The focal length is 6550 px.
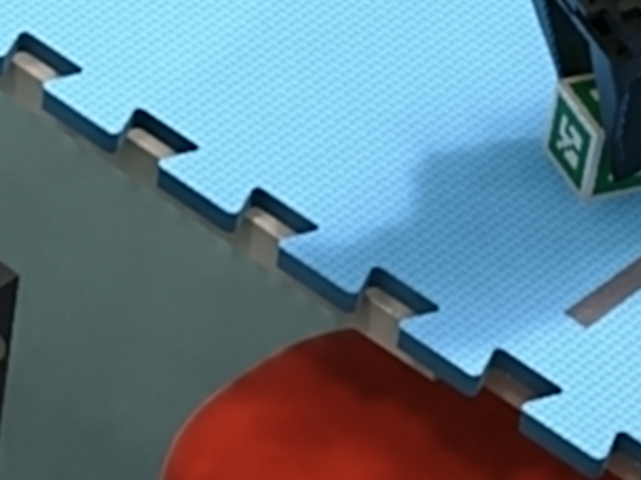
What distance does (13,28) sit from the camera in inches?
95.31

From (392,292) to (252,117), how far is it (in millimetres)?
97

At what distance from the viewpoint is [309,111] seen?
240.6cm

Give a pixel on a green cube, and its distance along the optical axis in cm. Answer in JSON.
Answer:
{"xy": [574, 132], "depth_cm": 238.1}

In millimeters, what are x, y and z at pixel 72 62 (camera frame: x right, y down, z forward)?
(-91, -65, 2411)

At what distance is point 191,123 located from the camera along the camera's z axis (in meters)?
2.392

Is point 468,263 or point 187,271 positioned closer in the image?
point 468,263

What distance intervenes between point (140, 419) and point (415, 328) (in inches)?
27.16

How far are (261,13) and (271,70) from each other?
33 millimetres

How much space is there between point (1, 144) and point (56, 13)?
0.704 metres

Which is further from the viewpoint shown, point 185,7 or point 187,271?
point 187,271

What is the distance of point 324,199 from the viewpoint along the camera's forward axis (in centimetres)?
236.9

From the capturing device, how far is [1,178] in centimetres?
311.3

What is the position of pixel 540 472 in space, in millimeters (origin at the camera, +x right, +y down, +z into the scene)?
(80, 84, 2378)

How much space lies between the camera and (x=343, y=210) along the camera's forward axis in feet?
7.762

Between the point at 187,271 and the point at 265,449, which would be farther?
the point at 187,271

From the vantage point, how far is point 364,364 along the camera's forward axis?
242.0 centimetres

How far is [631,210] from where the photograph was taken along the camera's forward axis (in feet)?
7.830
